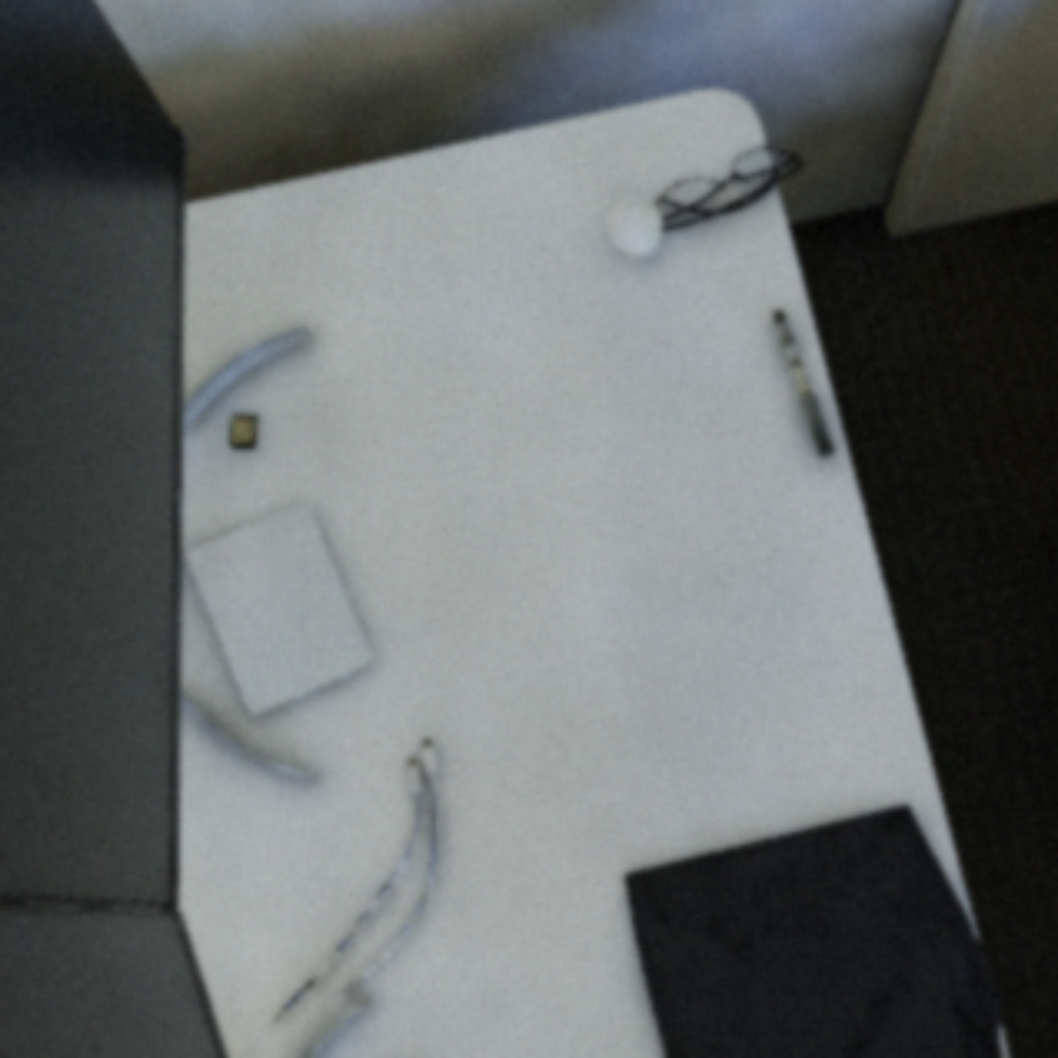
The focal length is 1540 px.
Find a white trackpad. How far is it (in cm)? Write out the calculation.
Location: (287, 600)
Edge pixels: (246, 529), (314, 691)
Span in the image = √((314 - 246)² + (691 - 529)²) = 176 px
Actual span ≈ 15.8 cm
Depth = focal length × actual span / span in the image = 1540 × 15.8 / 176 = 138.2 cm
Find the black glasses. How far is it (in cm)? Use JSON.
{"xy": [697, 194], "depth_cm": 138.8}
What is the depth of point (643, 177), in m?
1.41
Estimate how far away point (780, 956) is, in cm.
125.1
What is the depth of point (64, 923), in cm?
89.2
